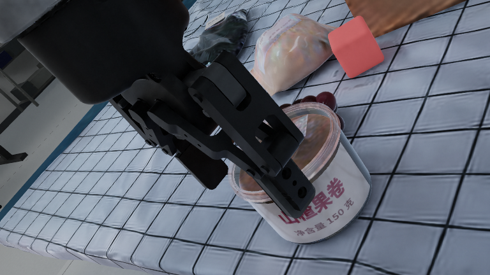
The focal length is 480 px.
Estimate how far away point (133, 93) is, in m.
0.28
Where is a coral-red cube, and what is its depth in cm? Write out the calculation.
Pixel: (360, 58)
Endpoints: (342, 25), (367, 69)
Size in the image = √((367 − 342)² + (69 − 25)²) = 51 px
True size ≈ 4.8 cm
Depth = focal length × true size / size in the image = 480 × 4.8 / 51 = 45.2 cm
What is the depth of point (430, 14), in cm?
44.1
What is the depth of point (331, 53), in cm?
48.3
